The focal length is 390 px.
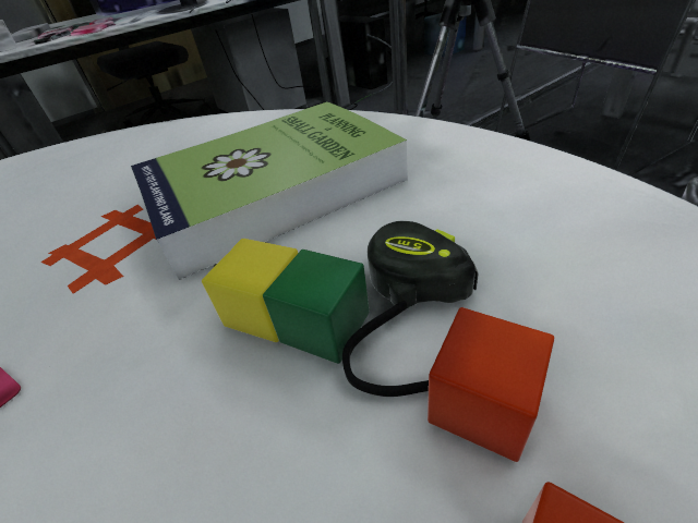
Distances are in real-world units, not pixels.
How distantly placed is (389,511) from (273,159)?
32.9cm

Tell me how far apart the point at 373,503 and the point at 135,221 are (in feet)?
1.249

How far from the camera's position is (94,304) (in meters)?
0.335

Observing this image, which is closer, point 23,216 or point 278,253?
point 278,253

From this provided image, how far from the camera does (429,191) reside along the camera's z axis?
1.334 feet

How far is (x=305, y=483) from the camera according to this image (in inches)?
8.13

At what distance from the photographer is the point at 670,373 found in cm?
22.8

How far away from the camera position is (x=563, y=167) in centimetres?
41.1

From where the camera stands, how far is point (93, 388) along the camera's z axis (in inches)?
10.59

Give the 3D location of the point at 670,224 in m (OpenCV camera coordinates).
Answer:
(0.267, -0.030, 0.324)

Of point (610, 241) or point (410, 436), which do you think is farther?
point (610, 241)

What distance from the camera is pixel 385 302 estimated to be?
297 mm

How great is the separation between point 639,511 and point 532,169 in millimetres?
323

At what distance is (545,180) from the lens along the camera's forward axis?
1.299ft

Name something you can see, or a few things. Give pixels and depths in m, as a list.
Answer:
- green cube [312, 307]: 0.232 m
- orange-red flat lattice [111, 274]: 0.364 m
- black tape measure [400, 256]: 0.277 m
- yellow cube [256, 258]: 0.274 m
- red cube [483, 391]: 0.180 m
- green book [284, 181]: 0.366 m

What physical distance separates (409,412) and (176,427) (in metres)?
0.143

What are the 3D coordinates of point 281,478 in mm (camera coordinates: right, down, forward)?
(-36, 117, 210)

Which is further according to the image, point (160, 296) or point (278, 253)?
point (160, 296)
